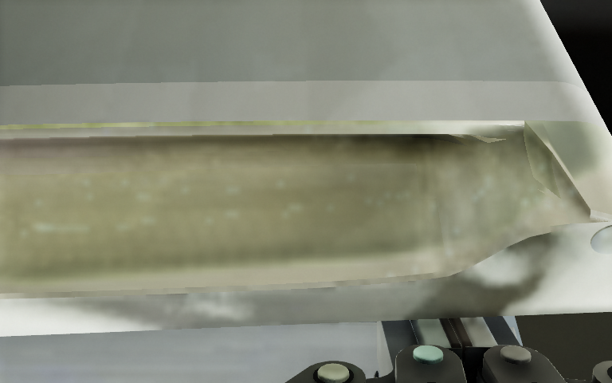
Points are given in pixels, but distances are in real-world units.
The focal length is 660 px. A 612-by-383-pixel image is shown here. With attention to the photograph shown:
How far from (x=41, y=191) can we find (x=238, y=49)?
0.181 feet

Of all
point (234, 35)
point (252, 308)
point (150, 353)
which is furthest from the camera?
point (150, 353)

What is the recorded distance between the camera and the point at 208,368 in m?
0.192

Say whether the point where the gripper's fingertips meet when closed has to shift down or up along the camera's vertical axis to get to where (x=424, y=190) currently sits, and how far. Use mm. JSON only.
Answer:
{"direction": "up", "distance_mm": 32}

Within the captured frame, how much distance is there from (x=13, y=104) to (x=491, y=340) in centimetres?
11.0

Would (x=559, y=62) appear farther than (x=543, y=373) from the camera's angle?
Yes

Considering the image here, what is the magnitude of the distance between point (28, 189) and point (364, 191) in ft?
0.249

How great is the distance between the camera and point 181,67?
0.487ft

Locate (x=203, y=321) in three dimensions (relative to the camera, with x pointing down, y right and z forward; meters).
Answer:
(0.028, -0.022, 0.141)

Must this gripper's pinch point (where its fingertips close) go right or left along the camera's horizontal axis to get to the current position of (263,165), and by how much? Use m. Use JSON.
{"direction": "left", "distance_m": 0.041}

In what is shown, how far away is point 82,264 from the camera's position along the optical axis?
139 millimetres

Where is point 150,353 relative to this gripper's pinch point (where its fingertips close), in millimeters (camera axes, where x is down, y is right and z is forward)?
(16, -77, 27)

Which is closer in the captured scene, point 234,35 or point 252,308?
point 252,308

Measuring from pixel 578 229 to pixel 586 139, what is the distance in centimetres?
2.1

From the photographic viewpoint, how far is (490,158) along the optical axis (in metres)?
0.136

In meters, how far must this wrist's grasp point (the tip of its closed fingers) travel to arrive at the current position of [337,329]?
0.043

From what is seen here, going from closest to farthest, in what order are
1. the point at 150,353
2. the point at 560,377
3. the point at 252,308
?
the point at 560,377, the point at 252,308, the point at 150,353

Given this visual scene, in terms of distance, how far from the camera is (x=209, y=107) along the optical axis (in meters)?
0.138

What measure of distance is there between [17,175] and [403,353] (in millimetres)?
94

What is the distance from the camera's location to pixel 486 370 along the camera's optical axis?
122 millimetres

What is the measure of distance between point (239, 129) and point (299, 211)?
23 millimetres

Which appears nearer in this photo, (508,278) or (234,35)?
(508,278)

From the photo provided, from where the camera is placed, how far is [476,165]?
13.7 centimetres

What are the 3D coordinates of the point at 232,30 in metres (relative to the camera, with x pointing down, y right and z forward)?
(-0.039, -0.018, 0.159)

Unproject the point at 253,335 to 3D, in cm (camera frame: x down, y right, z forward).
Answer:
(4.4, -1.6, 20.1)

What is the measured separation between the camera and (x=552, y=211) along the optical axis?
0.404 feet

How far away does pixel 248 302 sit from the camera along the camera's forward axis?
13.6cm
